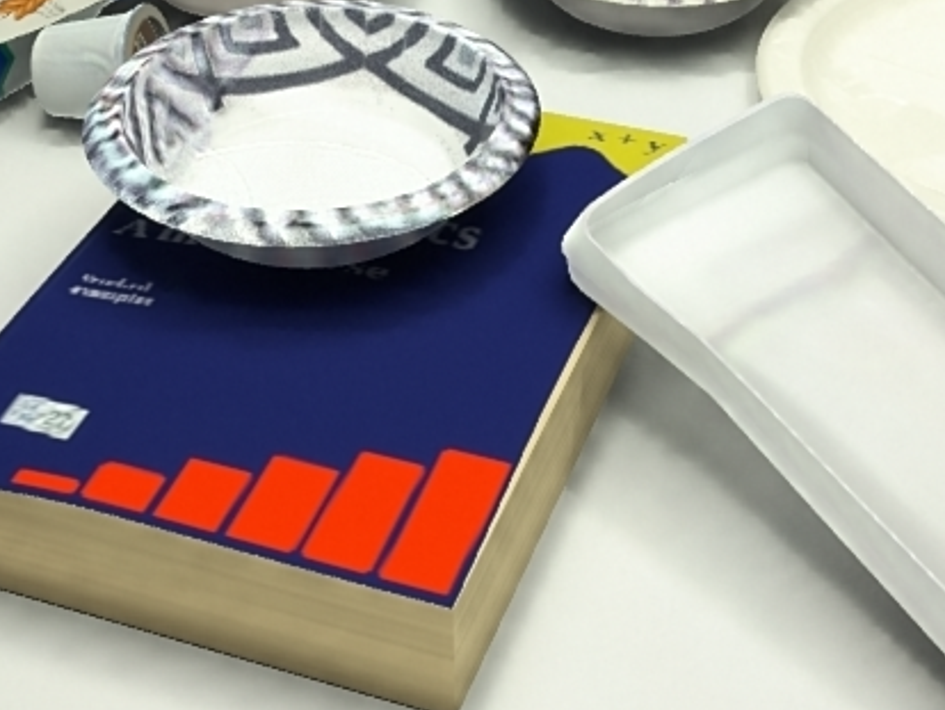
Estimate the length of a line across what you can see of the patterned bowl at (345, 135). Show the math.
Real size ≈ 15.1 cm
Edges: (82, 133), (538, 133)
Size in pixels = 538 − 82 = 456 px
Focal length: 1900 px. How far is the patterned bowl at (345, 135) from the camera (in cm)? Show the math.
Depth = focal length × real size / size in pixels = 1900 × 15.1 / 456 = 62.9 cm
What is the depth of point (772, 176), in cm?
65.7
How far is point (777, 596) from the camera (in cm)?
57.0
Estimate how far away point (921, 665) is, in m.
0.55
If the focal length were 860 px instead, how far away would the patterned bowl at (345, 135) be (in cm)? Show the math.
Depth = focal length × real size / size in pixels = 860 × 15.1 / 456 = 28.5 cm
